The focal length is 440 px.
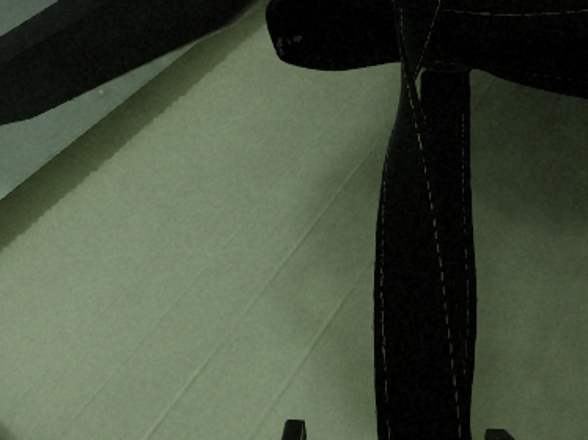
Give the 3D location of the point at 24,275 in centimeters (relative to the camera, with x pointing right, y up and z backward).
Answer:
(-35.8, -8.2, -58.4)

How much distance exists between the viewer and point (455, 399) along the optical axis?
14.5 centimetres

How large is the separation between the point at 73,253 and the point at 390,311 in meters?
0.53

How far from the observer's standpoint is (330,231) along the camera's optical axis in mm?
444

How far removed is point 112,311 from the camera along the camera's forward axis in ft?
1.53

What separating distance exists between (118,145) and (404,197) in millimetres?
708

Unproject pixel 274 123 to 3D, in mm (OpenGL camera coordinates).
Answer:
(-27, 126, -659)

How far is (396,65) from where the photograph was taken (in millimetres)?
662

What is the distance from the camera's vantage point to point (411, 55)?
0.780 ft

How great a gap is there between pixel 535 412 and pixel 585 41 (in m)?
0.23

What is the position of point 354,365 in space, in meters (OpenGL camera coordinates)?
(0.047, -0.115, -0.319)

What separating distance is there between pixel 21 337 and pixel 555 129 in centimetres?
61.1

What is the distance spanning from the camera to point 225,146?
657mm

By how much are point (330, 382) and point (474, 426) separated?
0.345ft

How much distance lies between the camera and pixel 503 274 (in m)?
0.34

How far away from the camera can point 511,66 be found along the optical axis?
0.29 metres

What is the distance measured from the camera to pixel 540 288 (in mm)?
318
